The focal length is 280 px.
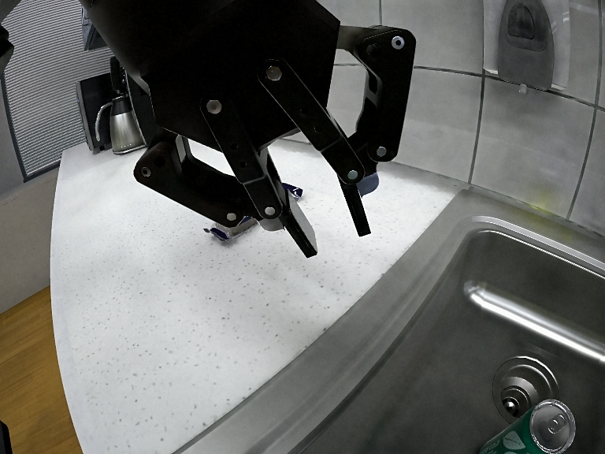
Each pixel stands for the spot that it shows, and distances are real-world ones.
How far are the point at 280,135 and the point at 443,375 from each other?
333mm

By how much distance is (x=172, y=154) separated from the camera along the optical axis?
0.362 ft

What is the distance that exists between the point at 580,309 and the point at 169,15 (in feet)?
1.68

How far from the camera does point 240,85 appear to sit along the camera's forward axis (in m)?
0.09

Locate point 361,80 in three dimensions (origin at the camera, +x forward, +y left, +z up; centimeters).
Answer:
(51.8, -12.3, 30.3)

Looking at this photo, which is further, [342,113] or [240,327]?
[342,113]

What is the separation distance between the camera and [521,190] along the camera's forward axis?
0.38 m

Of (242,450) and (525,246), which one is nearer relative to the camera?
(242,450)

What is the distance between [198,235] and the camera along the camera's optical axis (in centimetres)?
35.0

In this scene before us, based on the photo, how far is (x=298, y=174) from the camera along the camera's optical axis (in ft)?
1.70

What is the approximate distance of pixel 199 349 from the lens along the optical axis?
201mm

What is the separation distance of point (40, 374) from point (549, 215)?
6.676 ft

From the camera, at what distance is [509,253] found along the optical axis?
1.063 feet

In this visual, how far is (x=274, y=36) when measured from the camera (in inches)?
3.26

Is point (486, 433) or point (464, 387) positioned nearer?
point (486, 433)

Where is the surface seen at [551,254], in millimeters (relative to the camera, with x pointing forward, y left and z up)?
(275, -341, -38)

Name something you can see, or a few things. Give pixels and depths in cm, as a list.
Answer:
- steel coffee carafe [121,133]: 80.8 cm
- dispenser lever [523,50]: 21.9 cm

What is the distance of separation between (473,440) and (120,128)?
1.18 metres
